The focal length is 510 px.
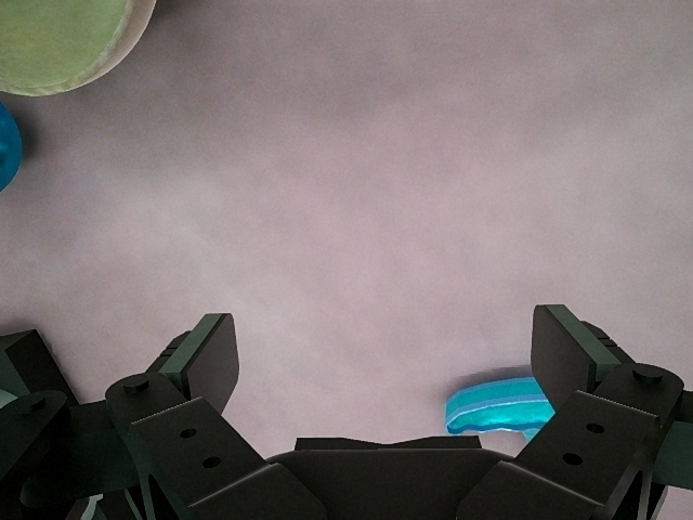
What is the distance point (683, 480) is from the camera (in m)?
0.095

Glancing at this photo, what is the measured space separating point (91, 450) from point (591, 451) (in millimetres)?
89

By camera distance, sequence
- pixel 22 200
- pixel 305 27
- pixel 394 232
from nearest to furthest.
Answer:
pixel 305 27 < pixel 394 232 < pixel 22 200

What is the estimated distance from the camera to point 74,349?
1.098ft

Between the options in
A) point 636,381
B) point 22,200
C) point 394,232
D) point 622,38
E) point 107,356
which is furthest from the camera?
point 107,356

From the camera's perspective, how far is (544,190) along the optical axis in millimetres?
233

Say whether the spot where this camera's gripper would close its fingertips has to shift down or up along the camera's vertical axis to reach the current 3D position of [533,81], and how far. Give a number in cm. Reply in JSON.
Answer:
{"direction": "up", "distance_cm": 9.7}

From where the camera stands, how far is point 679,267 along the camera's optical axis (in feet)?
0.768

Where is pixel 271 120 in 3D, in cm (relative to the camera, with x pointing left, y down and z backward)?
(3.7, -6.8, -24.7)

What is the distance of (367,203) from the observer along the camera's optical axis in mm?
253

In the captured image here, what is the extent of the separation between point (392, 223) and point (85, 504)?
0.182m

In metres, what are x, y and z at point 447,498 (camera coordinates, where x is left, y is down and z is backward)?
(-0.014, 0.033, -0.071)

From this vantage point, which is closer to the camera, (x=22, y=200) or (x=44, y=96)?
(x=44, y=96)

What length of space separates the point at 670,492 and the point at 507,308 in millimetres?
145

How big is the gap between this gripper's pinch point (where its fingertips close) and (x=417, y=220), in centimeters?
11.0

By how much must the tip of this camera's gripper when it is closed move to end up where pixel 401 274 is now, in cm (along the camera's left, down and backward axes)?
(-1.8, -1.4, -11.3)

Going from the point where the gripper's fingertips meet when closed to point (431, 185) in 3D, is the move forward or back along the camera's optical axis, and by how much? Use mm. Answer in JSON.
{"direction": "forward", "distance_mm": 91}

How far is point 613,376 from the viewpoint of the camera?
98 millimetres

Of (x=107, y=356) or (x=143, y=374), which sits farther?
(x=107, y=356)

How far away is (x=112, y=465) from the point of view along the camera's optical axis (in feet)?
0.329

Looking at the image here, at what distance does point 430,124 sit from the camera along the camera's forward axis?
0.232 meters

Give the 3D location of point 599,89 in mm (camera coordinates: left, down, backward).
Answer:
(-106, -71, -213)

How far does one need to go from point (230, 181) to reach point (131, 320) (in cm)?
11.8

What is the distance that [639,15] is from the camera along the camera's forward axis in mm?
200

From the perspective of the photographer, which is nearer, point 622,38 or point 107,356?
point 622,38

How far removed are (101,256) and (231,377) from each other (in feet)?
0.645
